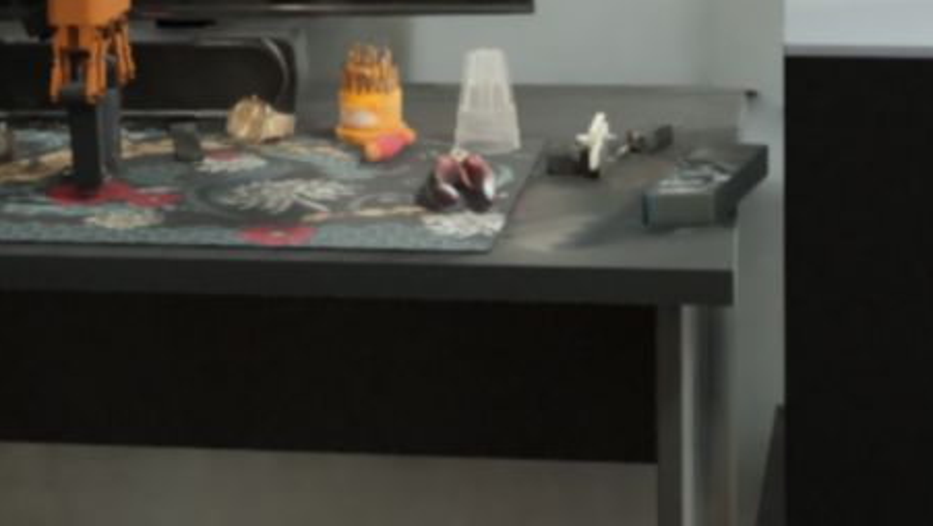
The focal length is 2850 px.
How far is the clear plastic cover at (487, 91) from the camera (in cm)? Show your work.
Physical size ≈ 8.0 cm
Edges: (487, 49), (487, 152)
Apparent size = 152 - 49 = 103 px
Depth = focal length × physical size / apparent size = 2850 × 8.0 / 103 = 221.4 cm
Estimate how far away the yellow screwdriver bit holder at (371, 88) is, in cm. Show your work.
Physical size ≈ 4.8 cm
Edges: (339, 94), (399, 87)
Apparent size = √((399 - 339)² + (94 - 87)²) = 60 px
Depth = focal length × physical size / apparent size = 2850 × 4.8 / 60 = 228.0 cm
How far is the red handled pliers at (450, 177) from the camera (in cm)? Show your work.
Physical size ≈ 5.1 cm
Edges: (426, 177), (494, 177)
Apparent size = 494 - 426 = 68 px
Depth = focal length × physical size / apparent size = 2850 × 5.1 / 68 = 213.7 cm
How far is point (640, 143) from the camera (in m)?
2.21
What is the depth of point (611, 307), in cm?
248.3
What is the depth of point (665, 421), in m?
1.96
